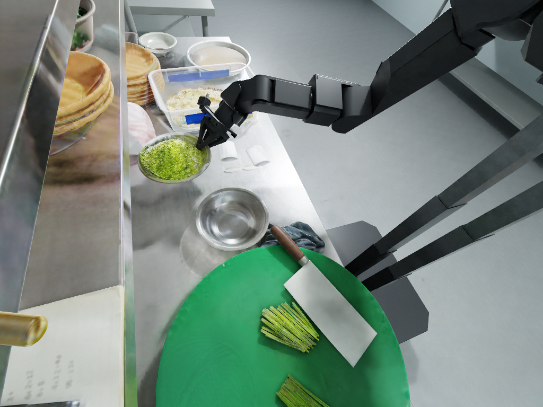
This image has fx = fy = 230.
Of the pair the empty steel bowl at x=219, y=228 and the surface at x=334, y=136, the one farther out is the surface at x=334, y=136.
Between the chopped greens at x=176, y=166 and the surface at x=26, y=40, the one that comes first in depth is the surface at x=26, y=40.
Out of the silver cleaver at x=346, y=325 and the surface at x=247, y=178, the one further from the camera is the surface at x=247, y=178.
